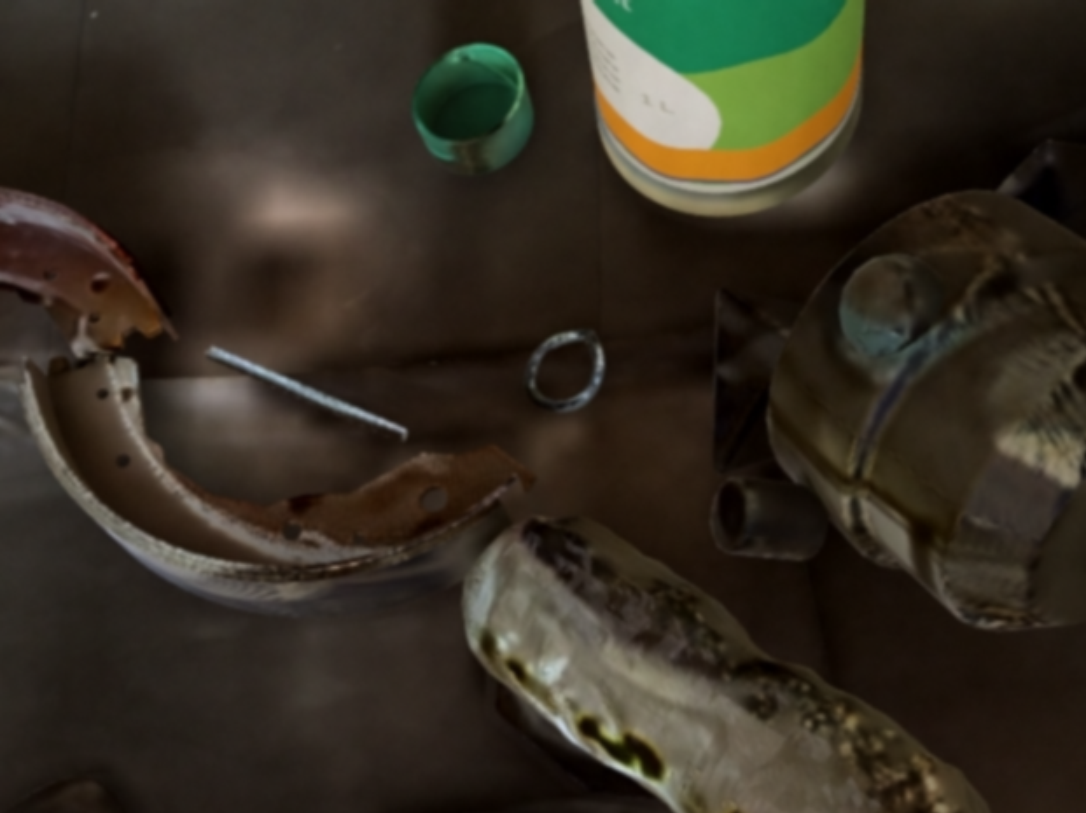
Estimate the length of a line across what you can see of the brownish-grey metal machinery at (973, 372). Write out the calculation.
True span ~ 13.2 cm
Edges: (970, 190), (979, 629)
Span in pixels = sqrt((979 - 970)**2 + (629 - 190)**2) = 439 px
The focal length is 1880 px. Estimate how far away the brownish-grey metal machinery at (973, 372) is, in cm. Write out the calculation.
Distance from the camera = focal length * true span / span in pixels = 1880 * 13.2 / 439 = 56.5 cm
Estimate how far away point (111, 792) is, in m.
0.640
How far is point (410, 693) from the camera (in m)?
0.644
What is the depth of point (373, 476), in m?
0.672
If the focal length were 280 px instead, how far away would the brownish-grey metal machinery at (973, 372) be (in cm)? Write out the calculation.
Distance from the camera = focal length * true span / span in pixels = 280 * 13.2 / 439 = 8.4 cm
